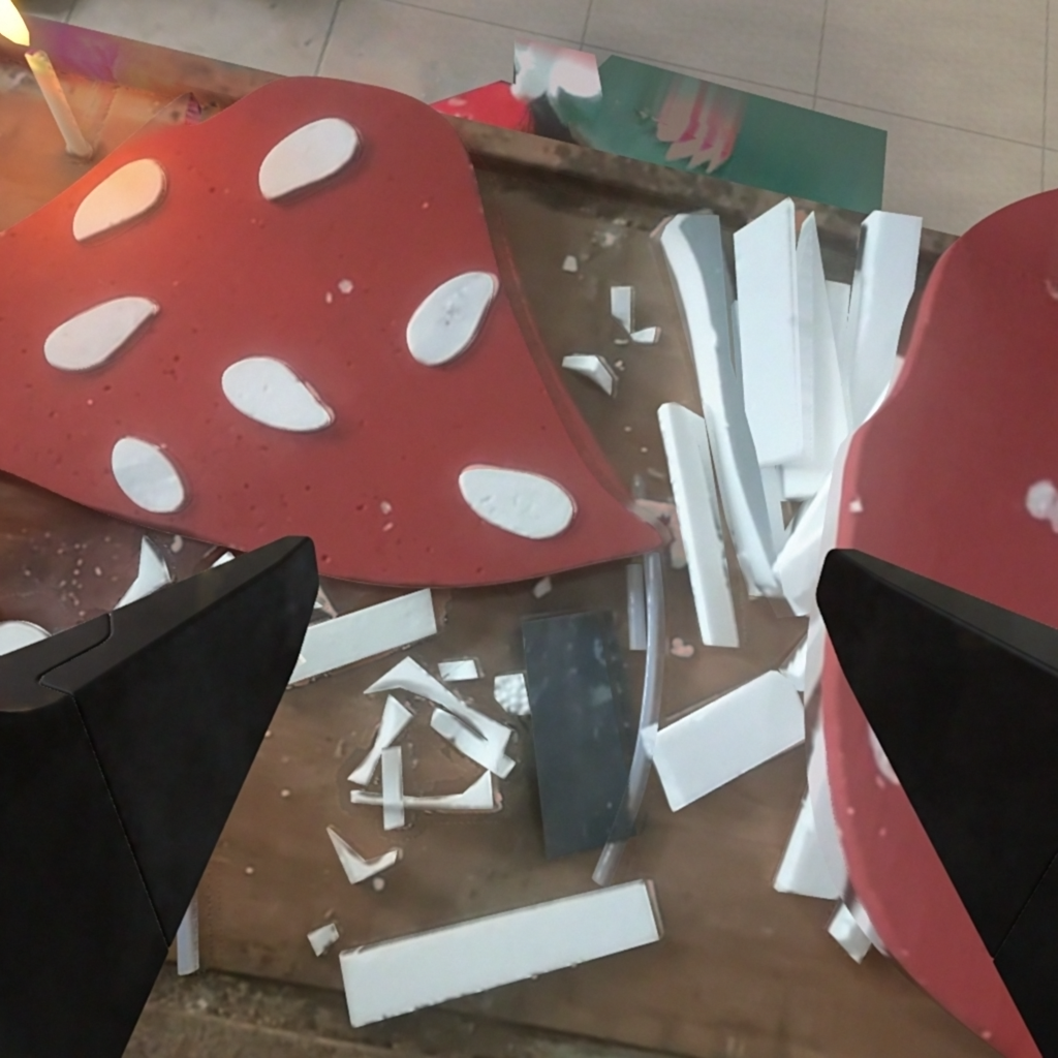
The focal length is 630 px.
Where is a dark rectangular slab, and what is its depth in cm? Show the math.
Location: (583, 808)
Edge pixels: (565, 614), (589, 848)
Size in the image = √((589 − 565)² + (848 − 614)²) = 235 px
Real size ≈ 11.3 cm
Depth = focal length × real size ÷ size in the image = 630 × 11.3 ÷ 235 = 30.3 cm
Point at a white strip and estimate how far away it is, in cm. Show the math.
Location: (765, 328)
Edge pixels: (739, 334), (798, 332)
Size in the image = √((798 − 739)² + (334 − 332)²) = 59 px
Real size ≈ 3.2 cm
Depth = focal length × real size ÷ size in the image = 630 × 3.2 ÷ 59 = 34.2 cm
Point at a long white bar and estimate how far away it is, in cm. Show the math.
Location: (617, 911)
Edge pixels: (345, 990), (651, 913)
Size in the image = √((651 − 345)² + (990 − 913)²) = 316 px
Real size ≈ 14.7 cm
Depth = focal length × real size ÷ size in the image = 630 × 14.7 ÷ 316 = 29.3 cm
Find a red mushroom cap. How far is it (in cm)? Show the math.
Location: (276, 328)
Edge pixels: (331, 77), (331, 577)
Size in the image = 577 − 77 = 500 px
Real size ≈ 28.4 cm
Depth = focal length × real size ÷ size in the image = 630 × 28.4 ÷ 500 = 35.8 cm
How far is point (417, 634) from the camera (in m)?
0.324
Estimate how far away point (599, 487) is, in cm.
33.4
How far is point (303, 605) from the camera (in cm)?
10.1
